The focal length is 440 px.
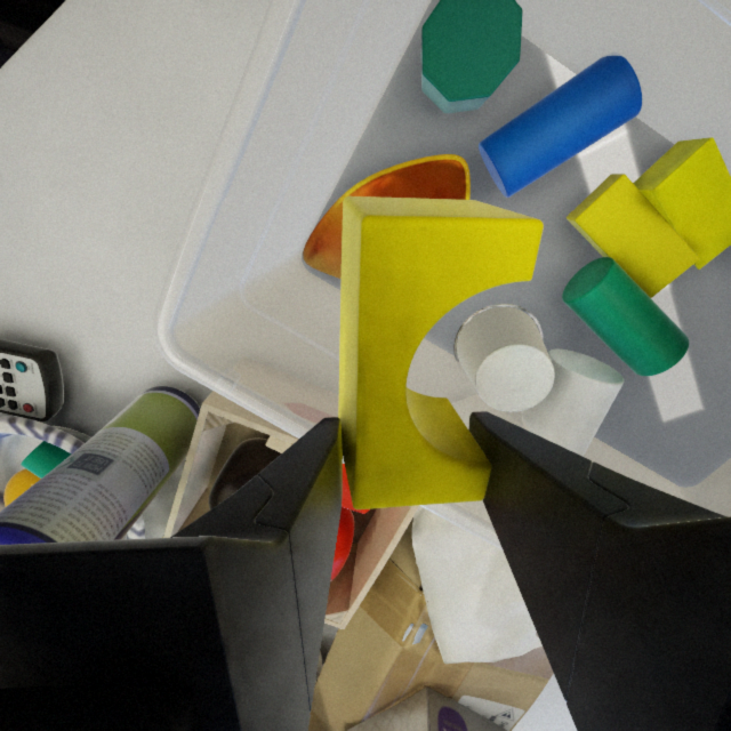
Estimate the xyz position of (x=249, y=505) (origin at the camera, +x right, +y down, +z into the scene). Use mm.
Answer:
(-17, 21, 64)

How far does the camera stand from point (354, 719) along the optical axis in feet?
1.14

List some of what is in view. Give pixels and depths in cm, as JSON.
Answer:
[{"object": "white cylinder", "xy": [509, 345], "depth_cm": 20.6}, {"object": "green toy cylinder", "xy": [611, 290], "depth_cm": 20.9}, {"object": "flat yellow block", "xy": [651, 258], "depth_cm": 21.6}, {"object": "blue cylinder", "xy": [600, 94], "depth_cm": 18.0}, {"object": "green toy block", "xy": [451, 74], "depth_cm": 17.4}]

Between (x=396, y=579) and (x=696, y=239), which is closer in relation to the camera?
(x=696, y=239)

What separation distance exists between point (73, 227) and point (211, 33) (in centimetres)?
13.5

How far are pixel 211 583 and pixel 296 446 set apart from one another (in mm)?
52

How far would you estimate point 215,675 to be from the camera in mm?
39

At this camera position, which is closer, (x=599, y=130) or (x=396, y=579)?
(x=599, y=130)

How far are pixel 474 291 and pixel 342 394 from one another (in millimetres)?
44

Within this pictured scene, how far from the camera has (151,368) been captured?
0.964 ft

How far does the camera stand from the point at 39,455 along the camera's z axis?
0.29m

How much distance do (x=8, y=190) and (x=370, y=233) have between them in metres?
0.29

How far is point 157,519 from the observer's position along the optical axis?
351 millimetres

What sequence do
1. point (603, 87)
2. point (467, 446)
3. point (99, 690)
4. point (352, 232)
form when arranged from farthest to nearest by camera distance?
point (603, 87) → point (467, 446) → point (352, 232) → point (99, 690)

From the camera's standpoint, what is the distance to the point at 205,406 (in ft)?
0.75

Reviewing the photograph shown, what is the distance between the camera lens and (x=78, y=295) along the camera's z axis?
10.91 inches

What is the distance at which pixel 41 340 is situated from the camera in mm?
294

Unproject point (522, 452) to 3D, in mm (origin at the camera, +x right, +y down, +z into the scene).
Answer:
(29, 16, 80)
